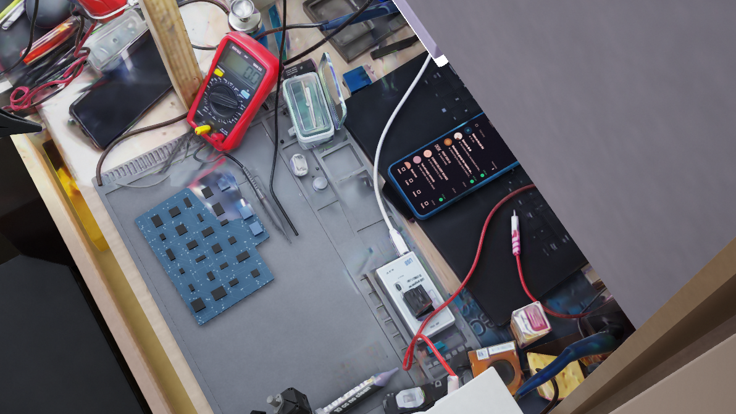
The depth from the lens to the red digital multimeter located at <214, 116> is 1199 millimetres.
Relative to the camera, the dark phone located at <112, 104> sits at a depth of 1247 millimetres.
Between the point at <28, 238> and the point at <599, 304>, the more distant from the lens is the point at <28, 238>.
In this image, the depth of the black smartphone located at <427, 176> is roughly 1196 millimetres.
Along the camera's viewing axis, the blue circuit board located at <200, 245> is 1182 millimetres out.
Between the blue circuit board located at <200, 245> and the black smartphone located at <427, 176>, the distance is 281 millimetres.
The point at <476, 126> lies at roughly 1217 millimetres from the camera.
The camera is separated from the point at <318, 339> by 1147 millimetres.
